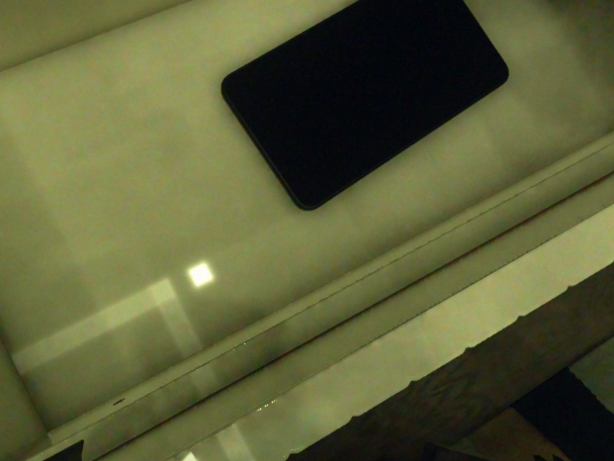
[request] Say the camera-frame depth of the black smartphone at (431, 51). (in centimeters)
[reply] approx. 29.2 cm
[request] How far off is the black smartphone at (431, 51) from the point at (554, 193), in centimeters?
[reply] approx. 11.3 cm
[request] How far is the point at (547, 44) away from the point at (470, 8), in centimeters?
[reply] approx. 5.5 cm
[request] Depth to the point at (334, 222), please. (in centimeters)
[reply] approx. 27.5 cm
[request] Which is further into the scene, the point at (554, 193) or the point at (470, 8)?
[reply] the point at (470, 8)
